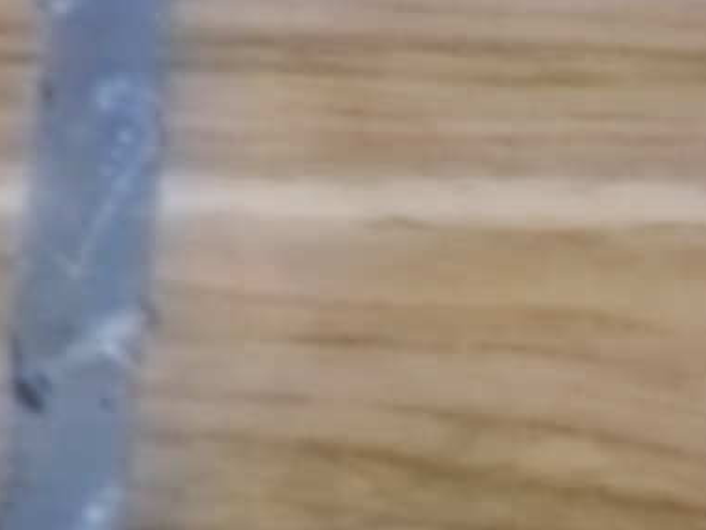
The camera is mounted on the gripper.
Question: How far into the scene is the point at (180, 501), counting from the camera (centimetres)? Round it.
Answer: Approximately 29 centimetres

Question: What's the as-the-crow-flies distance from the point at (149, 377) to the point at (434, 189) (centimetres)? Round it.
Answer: Approximately 5 centimetres

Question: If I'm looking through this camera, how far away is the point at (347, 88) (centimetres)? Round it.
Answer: Approximately 32 centimetres

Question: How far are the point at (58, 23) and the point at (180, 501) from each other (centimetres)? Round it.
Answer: Approximately 8 centimetres

